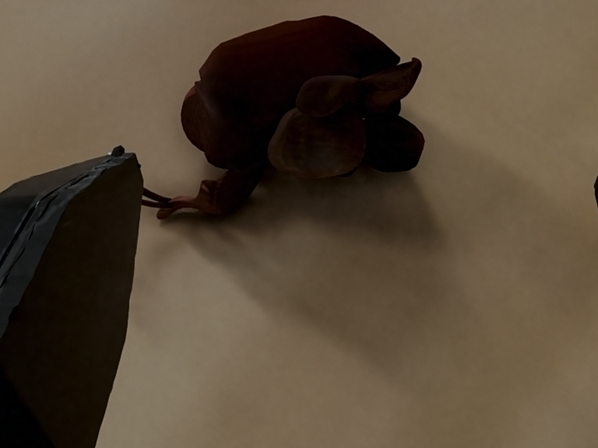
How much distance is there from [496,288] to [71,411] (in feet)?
0.72

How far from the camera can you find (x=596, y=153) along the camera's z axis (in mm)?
299

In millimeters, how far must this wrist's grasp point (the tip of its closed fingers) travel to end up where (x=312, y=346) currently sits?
145

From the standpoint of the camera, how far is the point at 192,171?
0.26 m

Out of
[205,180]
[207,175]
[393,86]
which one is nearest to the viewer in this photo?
[393,86]

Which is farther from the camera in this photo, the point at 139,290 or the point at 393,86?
the point at 139,290

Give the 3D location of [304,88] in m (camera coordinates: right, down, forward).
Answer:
(0.002, -0.048, 0.206)

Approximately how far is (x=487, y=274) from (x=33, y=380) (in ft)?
0.75

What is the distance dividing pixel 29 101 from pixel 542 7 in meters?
0.28

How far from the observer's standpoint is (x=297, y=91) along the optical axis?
21.5cm

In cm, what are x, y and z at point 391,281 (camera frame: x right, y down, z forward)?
(4.0, 2.5, 25.3)

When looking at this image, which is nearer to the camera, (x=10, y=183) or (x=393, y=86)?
(x=393, y=86)

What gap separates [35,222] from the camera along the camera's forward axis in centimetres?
7.2

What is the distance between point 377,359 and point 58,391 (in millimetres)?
182

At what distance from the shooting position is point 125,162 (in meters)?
0.10

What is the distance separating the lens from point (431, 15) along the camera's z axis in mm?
322

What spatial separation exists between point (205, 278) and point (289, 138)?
69 mm

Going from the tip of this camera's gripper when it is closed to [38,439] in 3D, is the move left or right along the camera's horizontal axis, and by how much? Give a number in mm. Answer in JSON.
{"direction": "left", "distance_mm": 41}

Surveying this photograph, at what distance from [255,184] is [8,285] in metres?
0.19

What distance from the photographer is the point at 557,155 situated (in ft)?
0.97

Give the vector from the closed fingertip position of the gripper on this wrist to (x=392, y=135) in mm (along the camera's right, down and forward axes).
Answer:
(27, -27, 138)

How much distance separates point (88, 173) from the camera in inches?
3.44

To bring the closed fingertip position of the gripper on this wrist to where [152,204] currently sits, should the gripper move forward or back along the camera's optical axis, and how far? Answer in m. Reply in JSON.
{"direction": "forward", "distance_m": 0.132}

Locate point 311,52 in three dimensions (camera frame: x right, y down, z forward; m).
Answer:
(0.005, -0.063, 0.213)

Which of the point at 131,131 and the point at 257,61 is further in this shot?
the point at 131,131

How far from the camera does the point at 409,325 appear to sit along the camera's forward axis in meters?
0.24

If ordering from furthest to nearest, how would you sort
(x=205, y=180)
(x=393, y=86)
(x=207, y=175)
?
(x=207, y=175)
(x=205, y=180)
(x=393, y=86)
